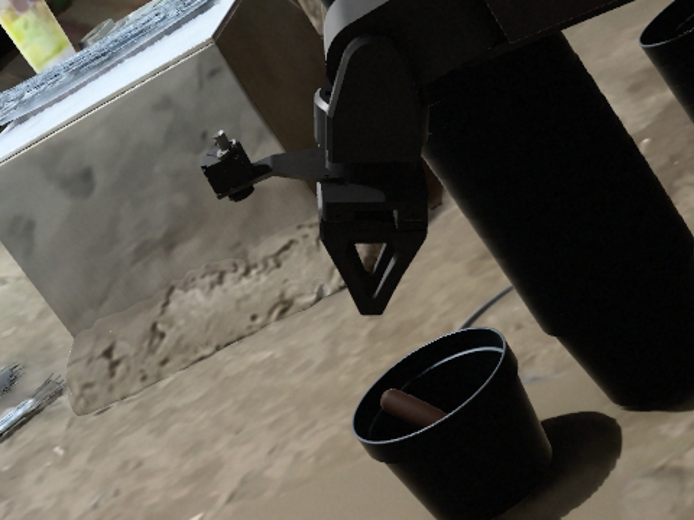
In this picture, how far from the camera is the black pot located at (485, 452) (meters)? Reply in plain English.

The black pot located at (485, 452) appears at a camera distance of 1.16 m.

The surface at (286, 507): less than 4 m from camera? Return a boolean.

true

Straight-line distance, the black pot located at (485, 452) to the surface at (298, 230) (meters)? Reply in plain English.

The segment joining the black pot located at (485, 452) and the surface at (298, 230) has a length of 0.70 m.

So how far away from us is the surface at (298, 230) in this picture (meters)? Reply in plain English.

From the viewpoint of this photo, the surface at (298, 230) is 1.82 m away.

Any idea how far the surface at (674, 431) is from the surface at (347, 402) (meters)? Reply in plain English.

A string stretched from the surface at (674, 431) to the surface at (347, 402) would measure 0.45 m.

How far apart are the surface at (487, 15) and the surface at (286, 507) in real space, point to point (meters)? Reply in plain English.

The surface at (487, 15) and the surface at (286, 507) sit about 0.65 m from each other.

